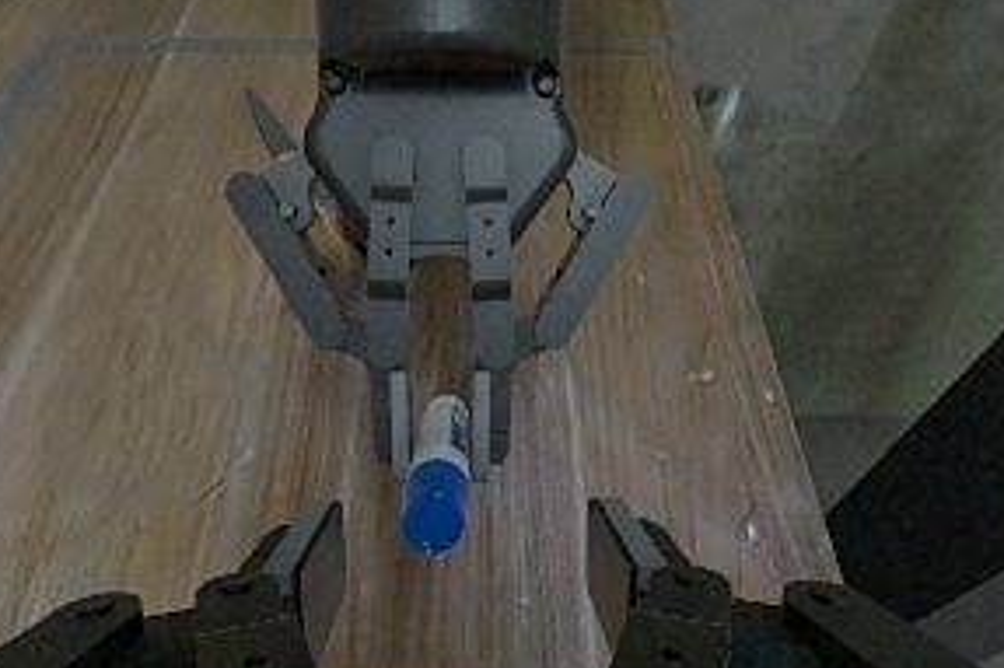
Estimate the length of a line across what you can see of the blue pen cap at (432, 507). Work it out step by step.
Physical size ~ 1.6 cm
Endpoints: (402, 507), (468, 507)
Apparent size = 468 - 402 = 66 px
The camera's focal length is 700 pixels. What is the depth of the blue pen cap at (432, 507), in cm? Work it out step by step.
Distance = focal length * physical size / apparent size = 700 * 1.6 / 66 = 17.0 cm
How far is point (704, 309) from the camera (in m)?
0.393
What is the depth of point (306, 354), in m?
0.371
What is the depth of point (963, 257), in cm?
103.6
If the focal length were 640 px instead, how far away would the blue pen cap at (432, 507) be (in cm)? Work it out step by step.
Distance = focal length * physical size / apparent size = 640 * 1.6 / 66 = 15.5 cm
